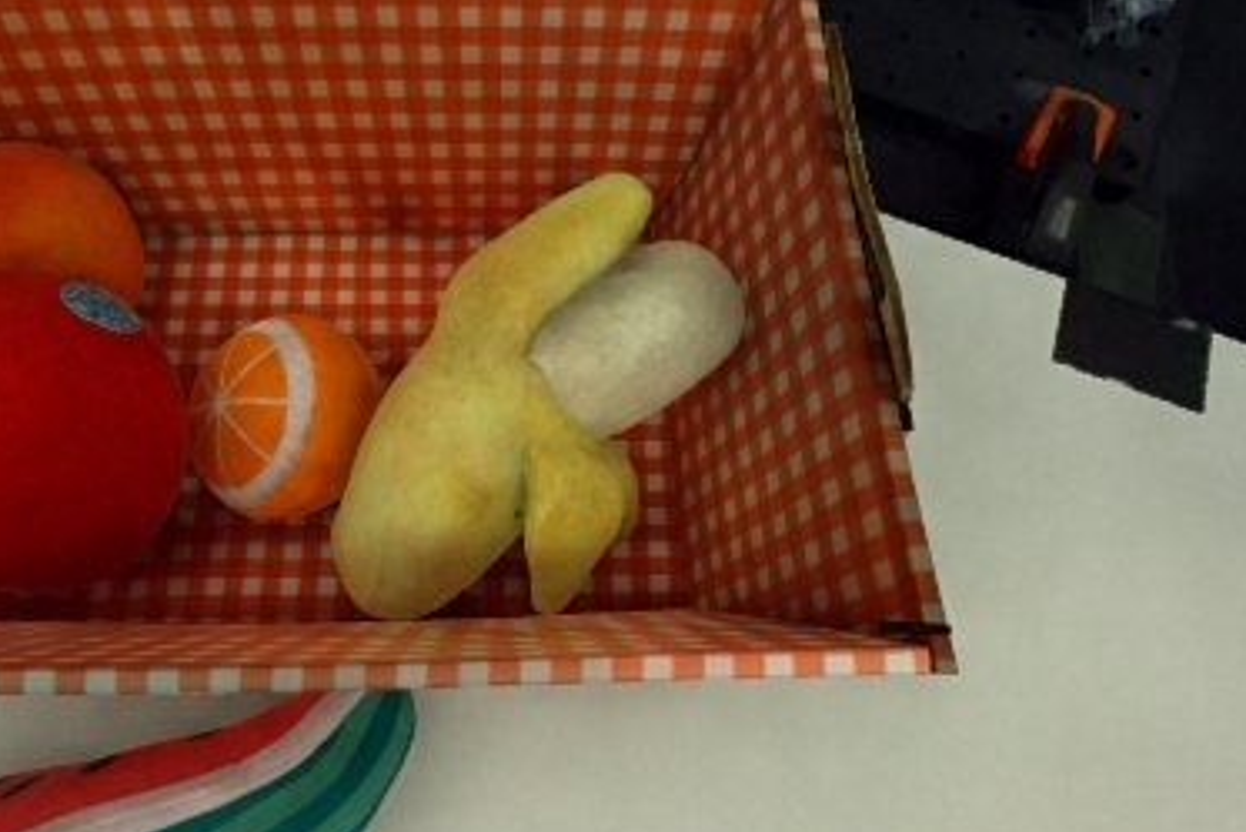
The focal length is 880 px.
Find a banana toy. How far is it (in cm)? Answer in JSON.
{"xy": [549, 295], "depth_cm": 20.0}
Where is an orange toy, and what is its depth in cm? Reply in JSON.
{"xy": [272, 419], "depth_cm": 22.0}
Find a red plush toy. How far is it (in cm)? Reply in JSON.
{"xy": [41, 416], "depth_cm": 18.9}
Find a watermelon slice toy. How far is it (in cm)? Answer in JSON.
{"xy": [265, 806], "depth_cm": 19.4}
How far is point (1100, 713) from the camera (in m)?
0.25
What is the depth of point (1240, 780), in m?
0.25
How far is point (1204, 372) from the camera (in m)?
0.29
